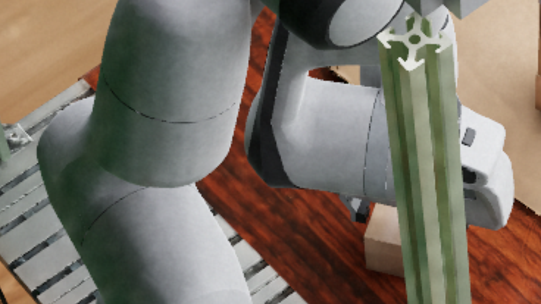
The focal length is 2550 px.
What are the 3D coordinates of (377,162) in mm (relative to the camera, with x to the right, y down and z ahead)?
(91, 9, 2192)

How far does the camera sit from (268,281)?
2489 millimetres

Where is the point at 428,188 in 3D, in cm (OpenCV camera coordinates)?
(9.0, 2.1, 145.7)

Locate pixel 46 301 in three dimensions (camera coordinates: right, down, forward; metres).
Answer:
(-0.219, 0.146, 2.497)

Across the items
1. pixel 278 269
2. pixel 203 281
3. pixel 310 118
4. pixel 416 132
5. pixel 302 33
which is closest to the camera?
pixel 416 132

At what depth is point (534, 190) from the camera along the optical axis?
2.513m

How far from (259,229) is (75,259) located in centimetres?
18.3

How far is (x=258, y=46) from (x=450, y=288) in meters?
1.085

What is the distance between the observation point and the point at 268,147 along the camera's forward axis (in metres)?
2.203

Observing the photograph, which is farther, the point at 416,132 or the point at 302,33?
the point at 302,33

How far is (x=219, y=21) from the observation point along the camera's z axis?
185.4 centimetres

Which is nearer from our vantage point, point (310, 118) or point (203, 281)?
point (203, 281)

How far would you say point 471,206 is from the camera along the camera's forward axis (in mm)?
2372

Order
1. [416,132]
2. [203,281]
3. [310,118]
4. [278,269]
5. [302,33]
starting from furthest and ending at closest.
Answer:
[278,269], [310,118], [203,281], [302,33], [416,132]

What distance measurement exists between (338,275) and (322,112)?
1.063ft

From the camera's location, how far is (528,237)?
2.491 metres

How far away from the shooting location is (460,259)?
154.7 centimetres

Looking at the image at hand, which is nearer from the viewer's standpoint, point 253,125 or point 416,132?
point 416,132

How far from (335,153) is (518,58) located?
460 millimetres

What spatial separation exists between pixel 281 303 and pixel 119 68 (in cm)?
62.8

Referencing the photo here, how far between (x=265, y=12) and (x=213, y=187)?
8.68 inches

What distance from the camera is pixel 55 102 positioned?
8.628 feet

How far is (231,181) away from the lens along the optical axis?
8.387 feet
